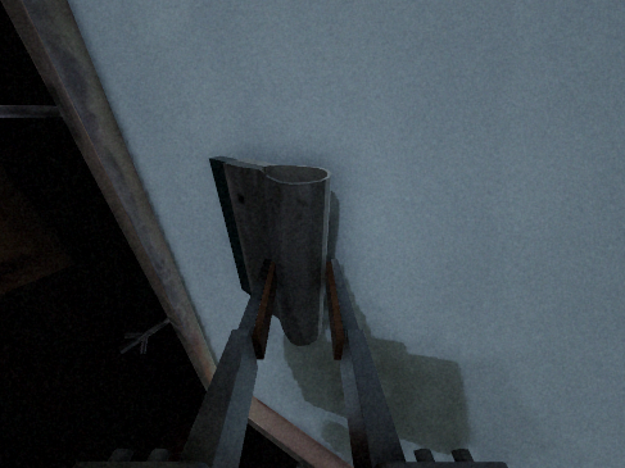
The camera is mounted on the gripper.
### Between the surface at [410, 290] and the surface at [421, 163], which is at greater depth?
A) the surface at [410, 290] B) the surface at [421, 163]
A) the surface at [410, 290]

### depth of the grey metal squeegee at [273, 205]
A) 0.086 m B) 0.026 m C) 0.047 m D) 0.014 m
A) 0.086 m

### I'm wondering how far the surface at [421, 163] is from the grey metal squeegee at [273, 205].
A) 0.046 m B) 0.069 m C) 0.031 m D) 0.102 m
B) 0.069 m

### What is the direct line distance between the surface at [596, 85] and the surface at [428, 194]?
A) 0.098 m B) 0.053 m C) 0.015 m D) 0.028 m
B) 0.053 m

